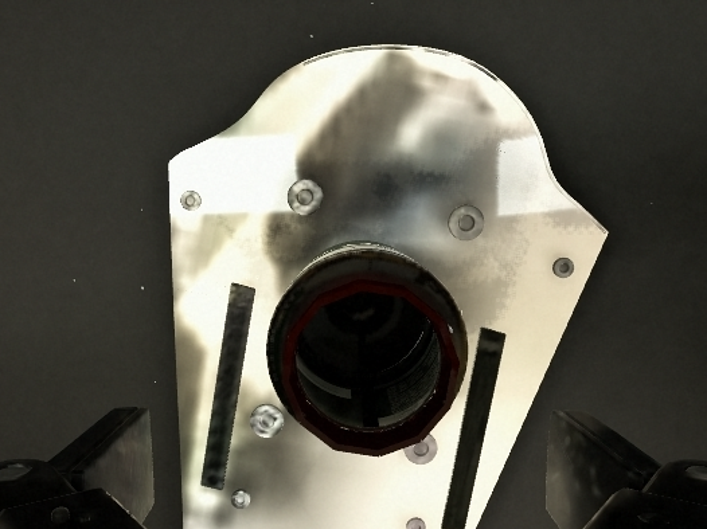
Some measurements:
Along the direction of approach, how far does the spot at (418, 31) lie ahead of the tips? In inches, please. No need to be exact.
About 7 in along the axis.
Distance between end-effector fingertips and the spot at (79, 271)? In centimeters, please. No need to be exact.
The gap is 22 cm.
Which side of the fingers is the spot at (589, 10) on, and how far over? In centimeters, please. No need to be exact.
Just about 11 cm to the right.
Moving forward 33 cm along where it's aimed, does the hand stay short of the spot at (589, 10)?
no
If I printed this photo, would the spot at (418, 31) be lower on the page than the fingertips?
No.
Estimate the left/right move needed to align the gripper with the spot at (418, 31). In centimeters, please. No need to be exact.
3 cm to the right, roughly.
